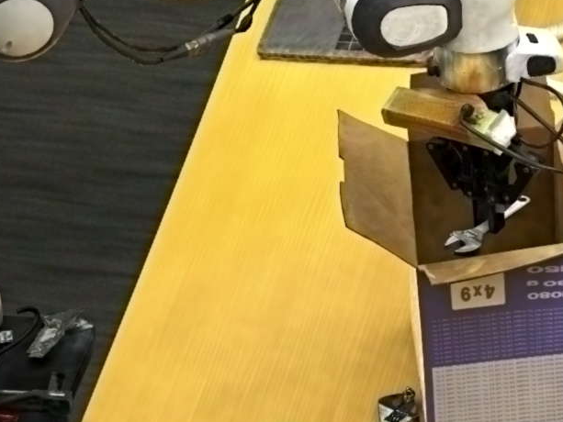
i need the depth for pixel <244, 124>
approx. 15.8 feet
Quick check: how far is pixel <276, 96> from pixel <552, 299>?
approx. 2.6 feet
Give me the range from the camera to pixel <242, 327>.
approx. 14.7 feet
